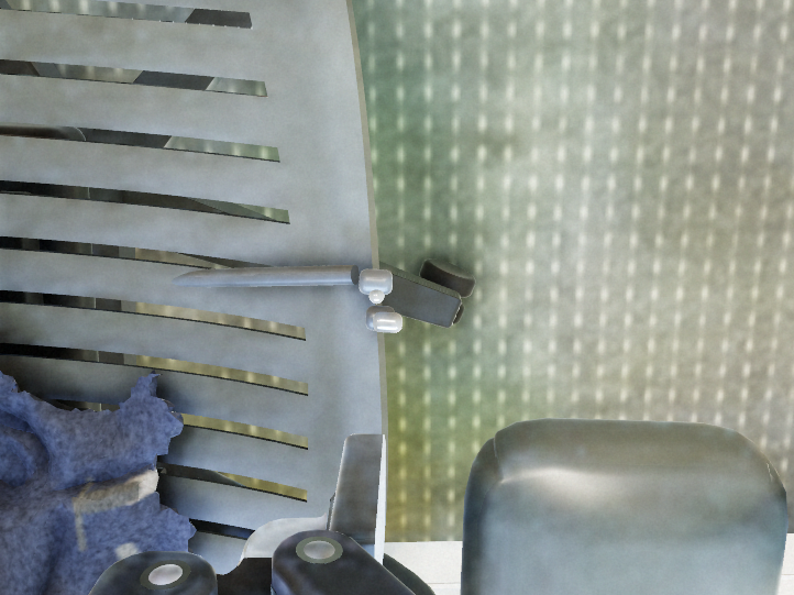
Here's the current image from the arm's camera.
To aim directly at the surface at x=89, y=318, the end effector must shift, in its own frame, down.
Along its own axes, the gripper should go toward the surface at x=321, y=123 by 7 cm left and 5 cm up.
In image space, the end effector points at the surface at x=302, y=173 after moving up.
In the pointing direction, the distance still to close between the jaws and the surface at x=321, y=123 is 19 cm.
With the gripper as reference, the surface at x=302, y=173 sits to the left.
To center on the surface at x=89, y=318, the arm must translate left.
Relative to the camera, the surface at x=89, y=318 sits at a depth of 41 cm.
